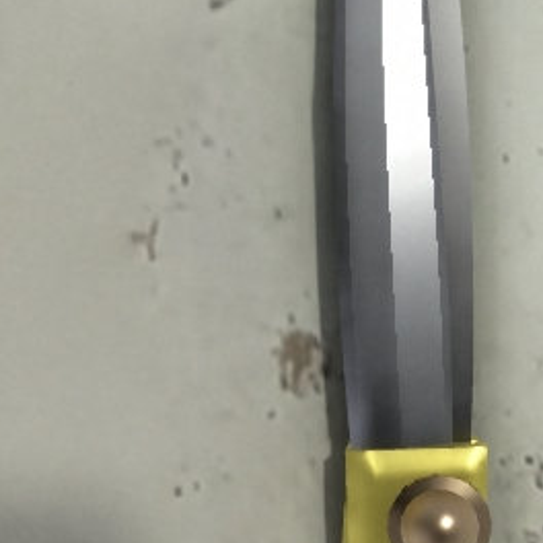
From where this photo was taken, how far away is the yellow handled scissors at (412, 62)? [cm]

13.3

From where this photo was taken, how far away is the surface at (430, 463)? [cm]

13.1

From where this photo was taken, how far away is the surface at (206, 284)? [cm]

15.1

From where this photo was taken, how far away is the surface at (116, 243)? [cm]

15.3

